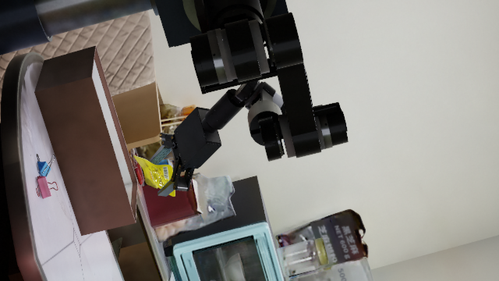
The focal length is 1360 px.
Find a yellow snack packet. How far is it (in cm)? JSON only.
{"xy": [161, 176], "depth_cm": 297.9}
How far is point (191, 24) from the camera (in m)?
2.443
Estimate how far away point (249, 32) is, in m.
2.165
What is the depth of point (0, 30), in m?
2.488
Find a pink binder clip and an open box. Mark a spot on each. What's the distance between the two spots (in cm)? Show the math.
Pink binder clip: at (44, 191), depth ~ 258.3 cm
Open box: at (111, 169), depth ~ 287.7 cm
Gap in the image plane ~ 10.3 cm
Depth gap = 287.7 - 258.3 = 29.4 cm
Distance = sqrt(gap in the image plane**2 + depth gap**2) = sqrt(10.3**2 + 29.4**2) = 31.2 cm
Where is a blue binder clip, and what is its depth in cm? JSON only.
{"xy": [43, 168], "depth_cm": 262.7}
